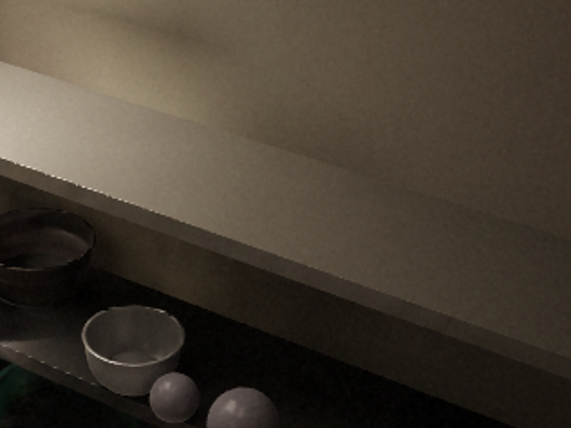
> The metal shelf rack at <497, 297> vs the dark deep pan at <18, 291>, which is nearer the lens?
The metal shelf rack is in front.
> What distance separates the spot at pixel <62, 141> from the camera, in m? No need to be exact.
Depth: 2.2 meters.
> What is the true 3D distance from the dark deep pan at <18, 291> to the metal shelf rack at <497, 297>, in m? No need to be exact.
My estimate is 1.1 meters.
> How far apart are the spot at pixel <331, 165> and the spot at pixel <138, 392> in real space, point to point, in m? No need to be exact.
Roughly 0.6 meters.
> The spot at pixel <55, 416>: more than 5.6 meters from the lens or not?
No.
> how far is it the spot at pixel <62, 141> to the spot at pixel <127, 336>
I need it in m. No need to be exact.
About 0.5 meters apart.
